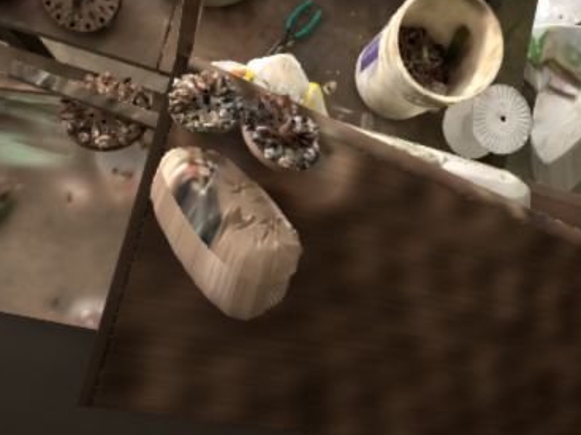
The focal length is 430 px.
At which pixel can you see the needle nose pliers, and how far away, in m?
(306, 30), 0.832 m

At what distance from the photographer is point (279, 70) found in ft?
2.221

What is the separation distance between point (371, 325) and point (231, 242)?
27.2 cm

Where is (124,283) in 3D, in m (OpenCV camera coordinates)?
(-0.223, 0.088, 0.579)

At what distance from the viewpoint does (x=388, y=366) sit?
0.717m

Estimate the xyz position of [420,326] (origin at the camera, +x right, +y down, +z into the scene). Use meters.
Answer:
(0.209, 0.176, 0.733)

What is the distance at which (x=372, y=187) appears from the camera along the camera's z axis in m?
0.696

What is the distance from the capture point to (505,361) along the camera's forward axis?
792mm

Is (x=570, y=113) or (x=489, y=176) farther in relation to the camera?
(x=570, y=113)

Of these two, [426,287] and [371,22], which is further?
[371,22]

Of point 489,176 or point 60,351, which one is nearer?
point 60,351

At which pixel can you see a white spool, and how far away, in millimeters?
(507, 114), 859 millimeters

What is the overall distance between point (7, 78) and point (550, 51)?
154.5 centimetres

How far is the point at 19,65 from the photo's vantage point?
2.029 ft

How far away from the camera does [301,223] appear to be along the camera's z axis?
659 millimetres

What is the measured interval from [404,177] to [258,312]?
1.034ft

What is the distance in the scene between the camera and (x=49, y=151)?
0.835 meters

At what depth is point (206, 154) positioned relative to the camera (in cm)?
59.2

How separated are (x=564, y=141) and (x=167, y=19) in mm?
1361
